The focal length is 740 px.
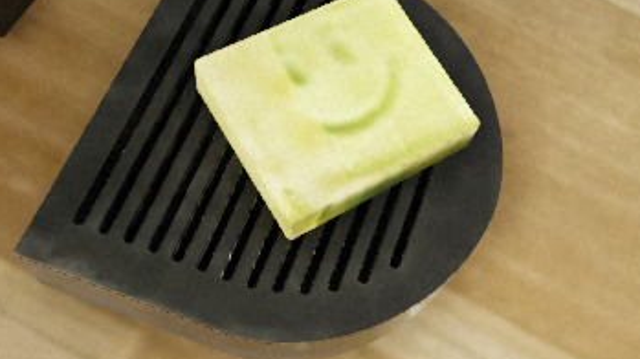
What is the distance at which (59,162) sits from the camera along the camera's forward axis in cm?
22.6

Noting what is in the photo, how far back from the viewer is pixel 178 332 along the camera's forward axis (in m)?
0.200

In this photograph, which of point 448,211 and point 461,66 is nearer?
point 448,211

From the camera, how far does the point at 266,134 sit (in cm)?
18.8

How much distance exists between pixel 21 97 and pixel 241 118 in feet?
0.278

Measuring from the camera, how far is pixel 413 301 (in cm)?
18.7

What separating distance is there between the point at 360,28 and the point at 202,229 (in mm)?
69

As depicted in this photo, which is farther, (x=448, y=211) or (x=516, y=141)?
(x=516, y=141)

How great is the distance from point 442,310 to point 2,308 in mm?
124

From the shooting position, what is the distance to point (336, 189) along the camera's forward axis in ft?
0.602

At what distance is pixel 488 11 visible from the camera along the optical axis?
267mm

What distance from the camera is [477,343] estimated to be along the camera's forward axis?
8.44 inches

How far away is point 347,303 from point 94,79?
11.3 centimetres

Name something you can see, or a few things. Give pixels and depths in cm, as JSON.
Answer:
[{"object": "yellow square block", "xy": [353, 83], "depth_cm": 19.7}]

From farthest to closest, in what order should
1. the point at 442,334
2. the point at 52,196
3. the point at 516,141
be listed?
1. the point at 516,141
2. the point at 442,334
3. the point at 52,196

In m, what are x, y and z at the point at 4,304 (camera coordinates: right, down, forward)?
(-0.086, 0.035, 0.207)

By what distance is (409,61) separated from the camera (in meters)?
0.201

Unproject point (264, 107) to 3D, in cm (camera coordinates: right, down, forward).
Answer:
(-1.4, -1.8, 19.1)
